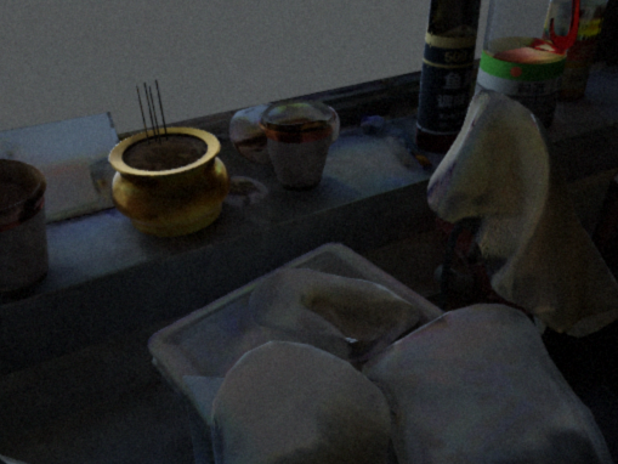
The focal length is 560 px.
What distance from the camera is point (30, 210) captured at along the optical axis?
43.4cm

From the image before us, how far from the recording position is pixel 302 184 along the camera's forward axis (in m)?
0.591

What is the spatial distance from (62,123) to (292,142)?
25.5 cm

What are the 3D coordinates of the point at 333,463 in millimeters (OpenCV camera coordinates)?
(13, 125, 302)

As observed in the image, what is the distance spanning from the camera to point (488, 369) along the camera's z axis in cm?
36.5

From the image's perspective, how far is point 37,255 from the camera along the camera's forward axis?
18.23 inches

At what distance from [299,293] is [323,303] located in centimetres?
1.9

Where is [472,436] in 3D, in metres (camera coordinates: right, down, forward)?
(0.094, 0.117, 0.320)

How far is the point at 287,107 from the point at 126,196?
0.189 metres

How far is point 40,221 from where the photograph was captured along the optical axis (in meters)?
0.454

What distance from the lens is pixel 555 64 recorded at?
662 millimetres

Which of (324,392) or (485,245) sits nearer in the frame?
(324,392)

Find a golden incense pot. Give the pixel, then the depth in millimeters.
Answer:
(176, 174), 495 millimeters

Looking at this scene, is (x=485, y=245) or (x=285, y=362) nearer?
(x=285, y=362)

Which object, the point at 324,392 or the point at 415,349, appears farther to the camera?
the point at 415,349

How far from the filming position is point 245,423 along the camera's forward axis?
1.046ft

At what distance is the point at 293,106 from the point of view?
58.9 centimetres

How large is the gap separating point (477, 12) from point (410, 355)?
15.29 inches

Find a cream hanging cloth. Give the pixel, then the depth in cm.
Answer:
(512, 187), 41.0 cm
